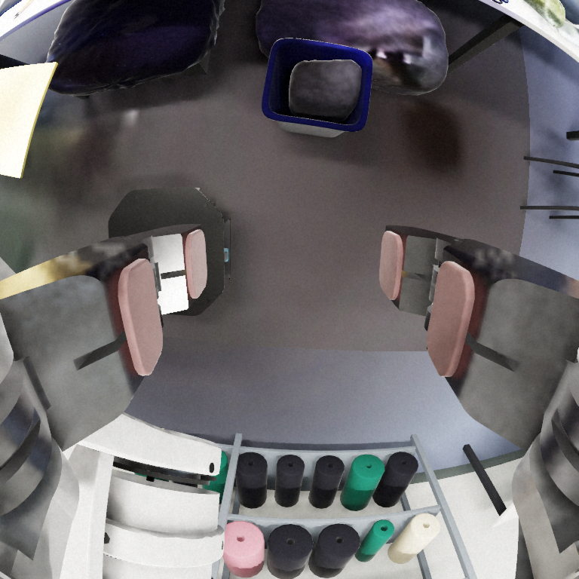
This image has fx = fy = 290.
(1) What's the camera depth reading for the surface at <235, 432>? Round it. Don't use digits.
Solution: One hundred sixty-eight centimetres.
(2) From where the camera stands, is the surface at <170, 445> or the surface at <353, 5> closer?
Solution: The surface at <170, 445>.
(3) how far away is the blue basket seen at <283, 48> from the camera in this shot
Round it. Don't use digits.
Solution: Seventy-eight centimetres.
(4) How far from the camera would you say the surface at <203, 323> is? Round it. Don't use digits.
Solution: One hundred forty-four centimetres.
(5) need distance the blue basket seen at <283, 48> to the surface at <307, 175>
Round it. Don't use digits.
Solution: Fifty-seven centimetres.
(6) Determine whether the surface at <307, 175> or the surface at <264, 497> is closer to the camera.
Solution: The surface at <307, 175>.
